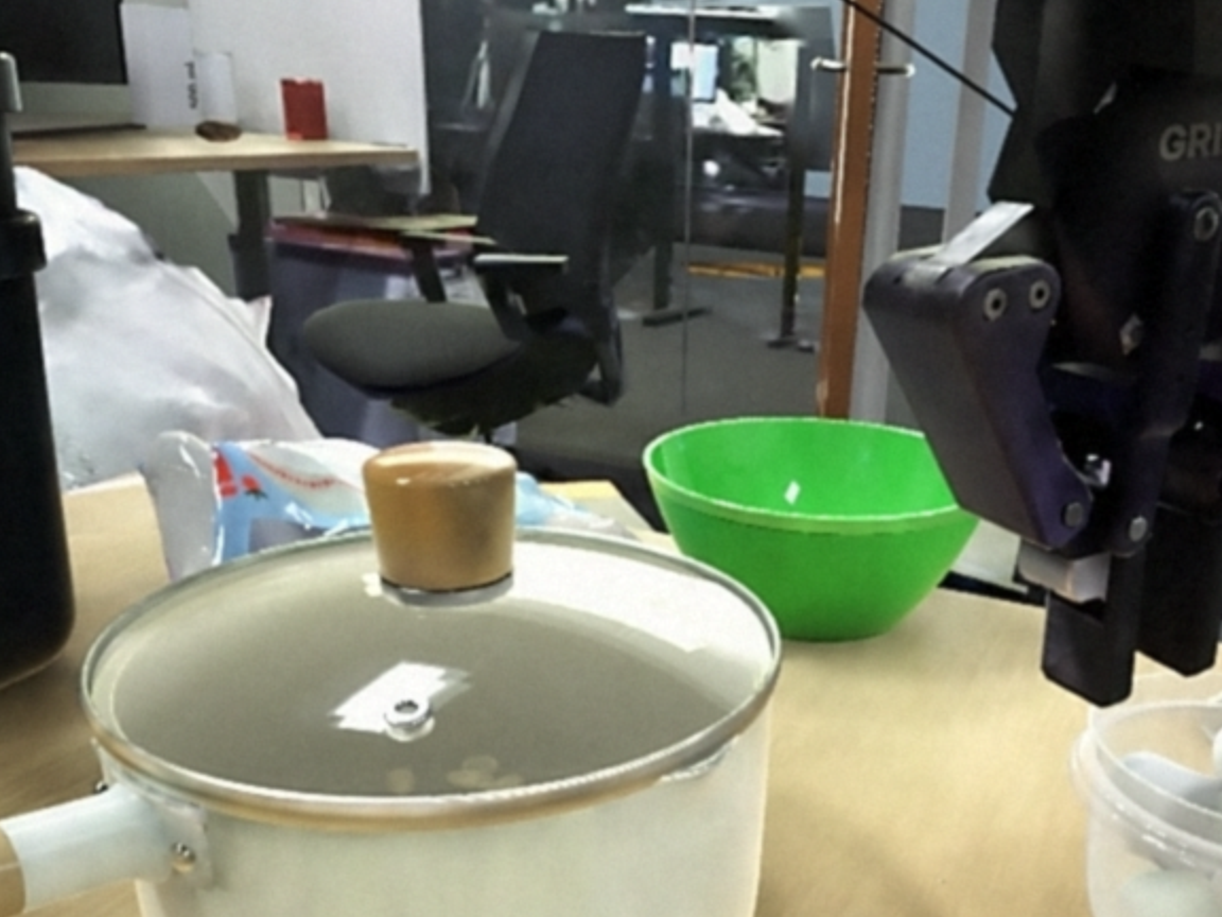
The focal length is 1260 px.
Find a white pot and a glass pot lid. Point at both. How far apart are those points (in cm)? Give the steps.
White pot: pixel (597, 911), depth: about 27.6 cm
Glass pot lid: pixel (208, 671), depth: about 28.3 cm
Offset across the image: about 10.3 cm
Depth offset = 28.3 - 27.6 = 0.7 cm
Total distance = sqrt(offset across the image^2 + depth offset^2) = sqrt(10.3^2 + 0.7^2) = 10.3 cm
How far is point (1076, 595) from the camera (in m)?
0.256
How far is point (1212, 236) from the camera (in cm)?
22.6
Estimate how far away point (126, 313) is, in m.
0.886
